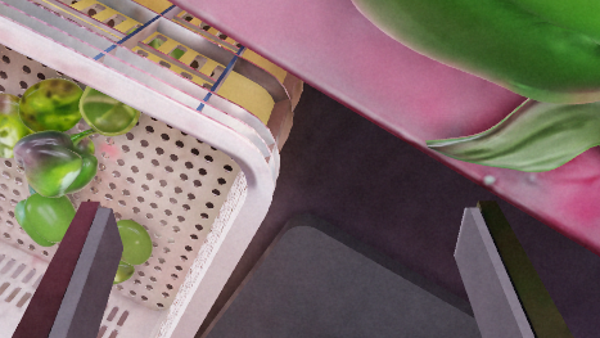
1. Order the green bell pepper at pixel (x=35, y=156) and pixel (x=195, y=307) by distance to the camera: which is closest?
Pixel (x=195, y=307), by the look of it.
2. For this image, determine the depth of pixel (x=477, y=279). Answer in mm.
It's about 112 mm away.
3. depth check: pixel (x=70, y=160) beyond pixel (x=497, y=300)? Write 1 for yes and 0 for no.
1
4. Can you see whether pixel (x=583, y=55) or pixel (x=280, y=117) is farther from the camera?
I'd go with pixel (x=280, y=117).
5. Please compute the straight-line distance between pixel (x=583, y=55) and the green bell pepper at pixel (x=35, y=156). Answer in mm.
Best guess: 584 mm.
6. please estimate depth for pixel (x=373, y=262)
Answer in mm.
I'd estimate 634 mm.
